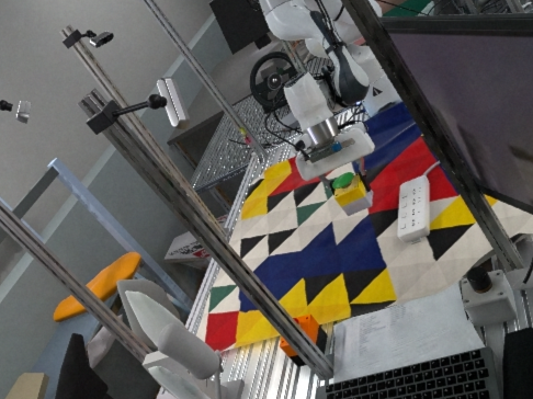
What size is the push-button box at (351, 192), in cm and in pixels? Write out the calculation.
Actual size ≈ 10.6 cm
Edge pixels: (338, 176), (364, 209)
Size in pixels = √((364 − 338)² + (209 − 176)²) = 42 px
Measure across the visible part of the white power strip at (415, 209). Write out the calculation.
Actual size ≈ 7.6 cm
Edge pixels: (399, 209), (429, 209)
Size in pixels = 429 − 399 = 30 px
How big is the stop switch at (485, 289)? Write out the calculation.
Actual size ≈ 10.8 cm
Edge pixels: (481, 266), (493, 324)
Size in pixels = √((493 − 481)² + (324 − 266)²) = 59 px
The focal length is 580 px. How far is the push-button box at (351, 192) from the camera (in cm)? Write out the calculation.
Distance from the camera = focal length × actual size ÷ size in pixels = 580 × 10.6 ÷ 42 = 146.4 cm
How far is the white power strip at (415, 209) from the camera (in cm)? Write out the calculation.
Distance from the camera = focal length × actual size ÷ size in pixels = 580 × 7.6 ÷ 30 = 146.9 cm
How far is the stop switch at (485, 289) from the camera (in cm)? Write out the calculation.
Distance from the camera = focal length × actual size ÷ size in pixels = 580 × 10.8 ÷ 59 = 106.2 cm
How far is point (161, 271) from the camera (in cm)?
271.5
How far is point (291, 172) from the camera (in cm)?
208.1
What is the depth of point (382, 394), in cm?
105.4
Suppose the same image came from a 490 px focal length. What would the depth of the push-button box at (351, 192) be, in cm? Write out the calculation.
Distance from the camera = focal length × actual size ÷ size in pixels = 490 × 10.6 ÷ 42 = 123.7 cm
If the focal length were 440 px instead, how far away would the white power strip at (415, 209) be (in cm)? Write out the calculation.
Distance from the camera = focal length × actual size ÷ size in pixels = 440 × 7.6 ÷ 30 = 111.5 cm
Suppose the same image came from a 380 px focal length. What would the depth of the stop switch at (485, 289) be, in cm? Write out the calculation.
Distance from the camera = focal length × actual size ÷ size in pixels = 380 × 10.8 ÷ 59 = 69.6 cm
